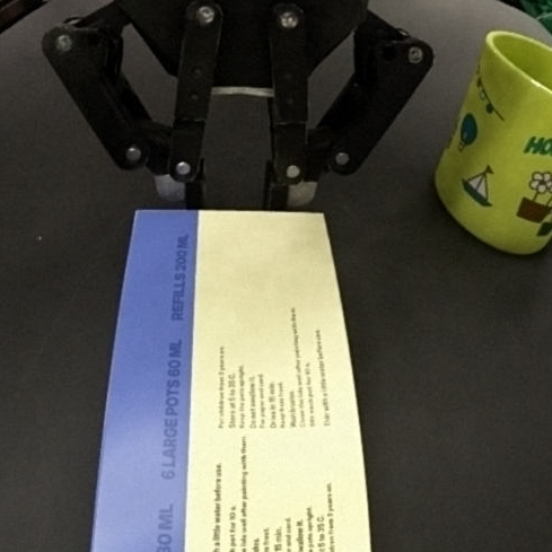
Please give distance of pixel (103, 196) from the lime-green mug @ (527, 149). The distance is about 215 mm.
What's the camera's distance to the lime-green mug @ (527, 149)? The lime-green mug @ (527, 149) sits about 185 mm away.
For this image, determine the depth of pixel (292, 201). Pixel (292, 201) sits about 179 mm away.
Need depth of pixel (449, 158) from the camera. Close to 236 mm.
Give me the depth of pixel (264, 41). 132 mm.
